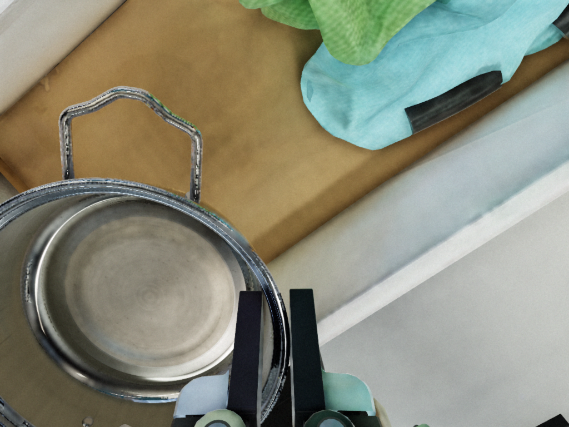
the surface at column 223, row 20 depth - 7.5 inches
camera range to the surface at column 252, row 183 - 8.5 inches
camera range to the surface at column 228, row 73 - 7.7 inches
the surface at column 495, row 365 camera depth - 40.3 inches
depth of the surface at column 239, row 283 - 5.6 inches
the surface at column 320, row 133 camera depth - 8.1 inches
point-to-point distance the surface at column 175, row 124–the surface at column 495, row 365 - 45.7 inches
